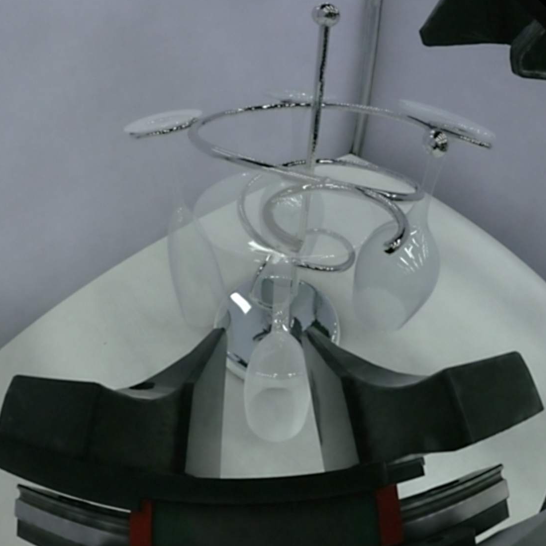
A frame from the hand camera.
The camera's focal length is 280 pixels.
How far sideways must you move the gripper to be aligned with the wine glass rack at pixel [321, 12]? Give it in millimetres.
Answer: Right by 33 mm.
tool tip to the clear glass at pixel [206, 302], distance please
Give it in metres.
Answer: 0.139 m.
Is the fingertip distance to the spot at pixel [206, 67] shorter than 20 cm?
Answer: No.
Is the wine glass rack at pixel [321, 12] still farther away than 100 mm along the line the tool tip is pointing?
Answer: No.
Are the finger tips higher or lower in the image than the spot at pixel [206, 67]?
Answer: Lower.
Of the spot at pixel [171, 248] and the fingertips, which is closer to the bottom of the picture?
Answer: The fingertips.
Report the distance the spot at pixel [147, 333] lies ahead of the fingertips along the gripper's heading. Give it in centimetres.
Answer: 10.5 cm.
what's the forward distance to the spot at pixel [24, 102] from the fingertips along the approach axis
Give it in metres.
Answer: 0.228 m.
